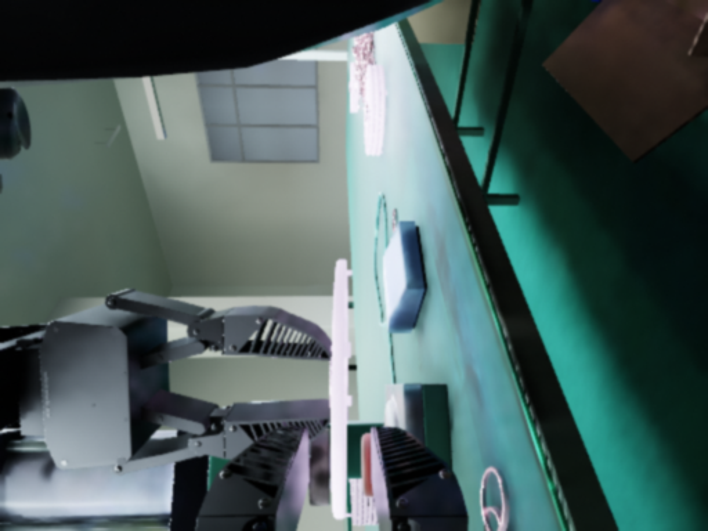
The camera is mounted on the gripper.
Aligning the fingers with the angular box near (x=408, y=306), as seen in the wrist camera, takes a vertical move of 10 millimetres up.
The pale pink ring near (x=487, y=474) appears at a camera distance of 248 millimetres.
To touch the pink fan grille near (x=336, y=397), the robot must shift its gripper 2 millimetres left, 18 millimetres up and 12 millimetres forward.
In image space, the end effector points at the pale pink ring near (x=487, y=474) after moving down.
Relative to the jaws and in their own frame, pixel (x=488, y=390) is 79 millimetres right, 1 millimetre up and 61 millimetres forward.
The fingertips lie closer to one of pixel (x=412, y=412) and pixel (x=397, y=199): pixel (x=412, y=412).
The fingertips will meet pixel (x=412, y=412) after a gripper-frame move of 48 millimetres right, 46 millimetres down and 136 millimetres forward.
